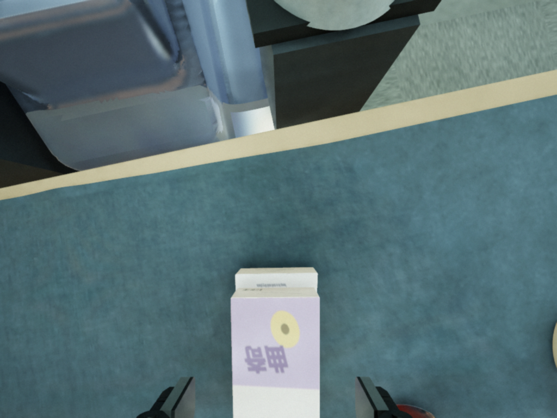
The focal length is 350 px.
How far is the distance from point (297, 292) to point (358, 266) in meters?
0.08

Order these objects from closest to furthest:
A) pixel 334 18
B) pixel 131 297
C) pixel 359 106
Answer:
1. pixel 334 18
2. pixel 131 297
3. pixel 359 106

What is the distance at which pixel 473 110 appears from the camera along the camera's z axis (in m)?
0.33

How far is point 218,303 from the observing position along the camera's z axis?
317 millimetres

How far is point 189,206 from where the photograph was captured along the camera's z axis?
12.64 inches

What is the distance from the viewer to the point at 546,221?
0.32 meters

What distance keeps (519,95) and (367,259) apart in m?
0.21

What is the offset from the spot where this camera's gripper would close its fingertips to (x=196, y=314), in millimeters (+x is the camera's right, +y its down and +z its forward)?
(-72, -4, 123)

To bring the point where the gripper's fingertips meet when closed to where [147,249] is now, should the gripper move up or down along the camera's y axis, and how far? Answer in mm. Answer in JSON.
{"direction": "up", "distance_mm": 63}

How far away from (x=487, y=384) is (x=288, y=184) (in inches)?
9.87

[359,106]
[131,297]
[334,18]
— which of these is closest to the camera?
[334,18]

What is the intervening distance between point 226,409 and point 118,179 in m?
0.23

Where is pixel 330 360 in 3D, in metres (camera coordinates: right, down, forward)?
(0.047, 0.134, 0.314)

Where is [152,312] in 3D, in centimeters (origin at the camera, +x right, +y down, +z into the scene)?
(-11.3, 9.3, 31.7)

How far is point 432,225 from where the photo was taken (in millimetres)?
319

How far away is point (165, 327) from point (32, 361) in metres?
0.12

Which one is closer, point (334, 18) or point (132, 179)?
point (334, 18)

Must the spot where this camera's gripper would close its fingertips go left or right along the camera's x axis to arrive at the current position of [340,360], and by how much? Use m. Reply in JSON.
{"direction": "right", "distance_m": 0.057}

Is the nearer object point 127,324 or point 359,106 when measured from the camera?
point 127,324

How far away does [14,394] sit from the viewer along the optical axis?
0.32 meters

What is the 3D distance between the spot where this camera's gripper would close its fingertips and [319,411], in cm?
6.5

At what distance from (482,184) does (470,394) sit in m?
0.19

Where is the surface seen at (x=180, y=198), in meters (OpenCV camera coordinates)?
(-0.089, -0.009, 0.321)

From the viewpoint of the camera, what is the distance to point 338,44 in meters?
0.34

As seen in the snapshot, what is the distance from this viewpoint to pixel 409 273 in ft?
1.04

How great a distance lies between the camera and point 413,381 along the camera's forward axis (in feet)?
1.03
